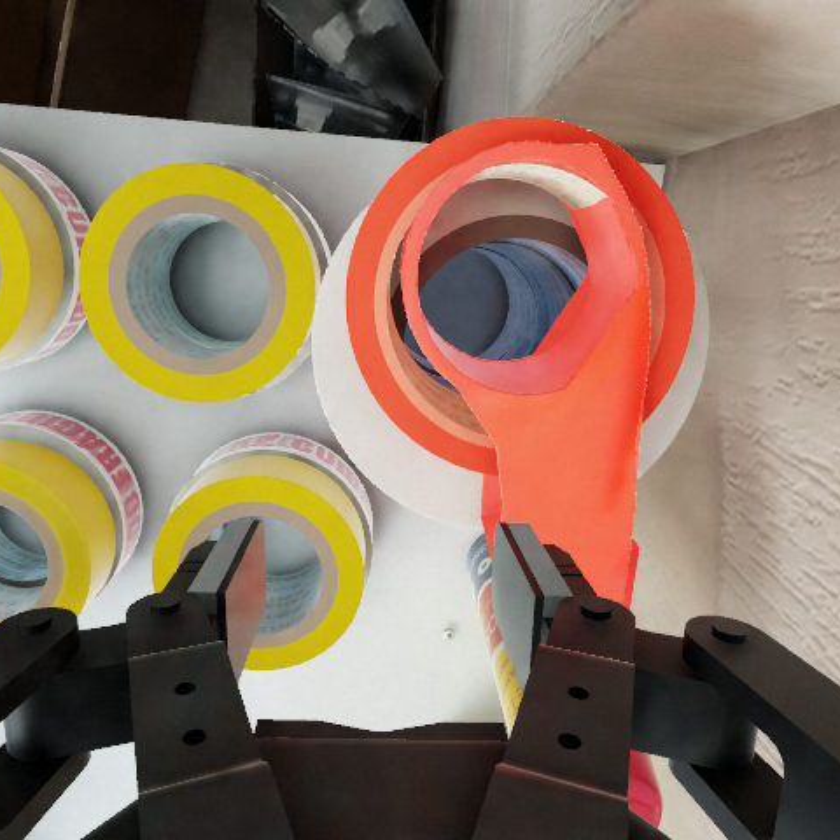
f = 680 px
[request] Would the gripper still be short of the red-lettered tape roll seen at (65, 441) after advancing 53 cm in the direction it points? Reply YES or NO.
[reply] NO
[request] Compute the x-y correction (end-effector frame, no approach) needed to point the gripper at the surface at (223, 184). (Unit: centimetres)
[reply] left 8.2 cm, up 10.4 cm
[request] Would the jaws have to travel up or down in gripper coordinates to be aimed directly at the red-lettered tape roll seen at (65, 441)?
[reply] down
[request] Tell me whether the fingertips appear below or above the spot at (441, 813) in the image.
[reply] above
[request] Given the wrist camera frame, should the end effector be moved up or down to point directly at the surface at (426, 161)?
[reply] up
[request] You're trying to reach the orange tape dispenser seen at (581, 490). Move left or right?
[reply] right
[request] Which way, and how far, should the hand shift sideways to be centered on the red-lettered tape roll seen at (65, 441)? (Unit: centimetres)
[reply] left 20.1 cm
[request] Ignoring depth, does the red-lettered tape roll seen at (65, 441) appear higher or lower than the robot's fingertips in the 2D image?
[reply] higher
